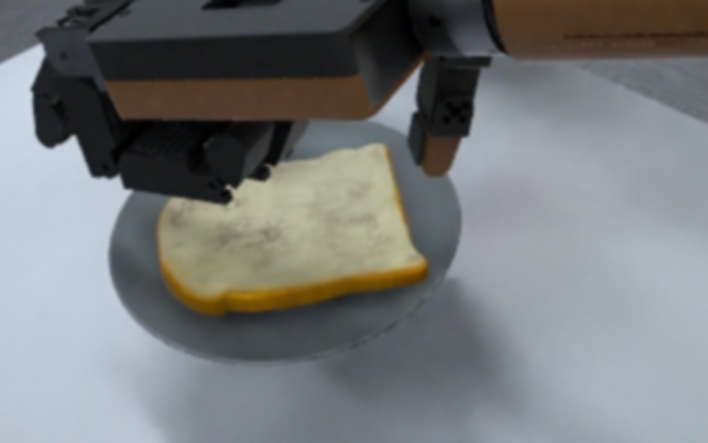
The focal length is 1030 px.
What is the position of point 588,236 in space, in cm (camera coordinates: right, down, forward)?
(16.4, 1.0, 71.1)

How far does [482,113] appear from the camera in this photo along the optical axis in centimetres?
82.2

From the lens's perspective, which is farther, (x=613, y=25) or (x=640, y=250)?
(x=640, y=250)

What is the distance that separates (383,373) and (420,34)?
322mm

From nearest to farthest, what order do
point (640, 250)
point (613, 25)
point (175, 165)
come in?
point (613, 25) → point (175, 165) → point (640, 250)

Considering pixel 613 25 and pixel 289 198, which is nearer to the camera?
pixel 613 25

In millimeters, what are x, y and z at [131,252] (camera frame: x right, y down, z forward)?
(-128, 18, 609)

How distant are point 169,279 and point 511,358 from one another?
21.7 centimetres

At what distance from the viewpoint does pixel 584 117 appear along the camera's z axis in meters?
0.805

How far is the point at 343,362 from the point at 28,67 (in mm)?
455

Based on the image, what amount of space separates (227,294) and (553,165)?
0.311 metres

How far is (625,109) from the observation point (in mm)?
808

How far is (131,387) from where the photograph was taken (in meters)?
0.659

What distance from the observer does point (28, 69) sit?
931mm

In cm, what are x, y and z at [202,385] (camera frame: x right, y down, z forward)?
(-9.4, 10.3, 65.4)

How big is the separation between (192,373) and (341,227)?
0.152m

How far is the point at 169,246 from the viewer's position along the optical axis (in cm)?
59.2

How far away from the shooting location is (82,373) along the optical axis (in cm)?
67.2

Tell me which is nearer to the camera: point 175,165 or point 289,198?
point 175,165

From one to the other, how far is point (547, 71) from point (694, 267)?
243 millimetres

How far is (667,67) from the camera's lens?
206.1 cm

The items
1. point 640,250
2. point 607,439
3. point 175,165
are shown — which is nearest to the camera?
point 175,165

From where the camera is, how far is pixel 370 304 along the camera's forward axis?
0.568m
